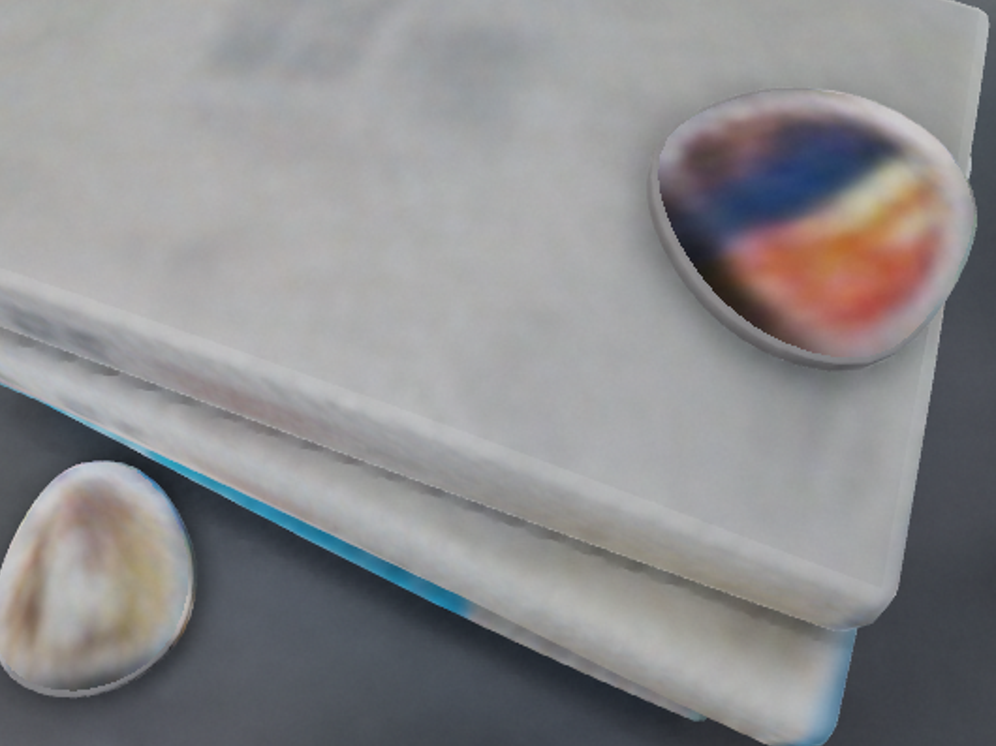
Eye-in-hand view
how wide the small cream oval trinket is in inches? 2.2 inches.
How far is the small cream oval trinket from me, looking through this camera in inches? 7.7 inches.
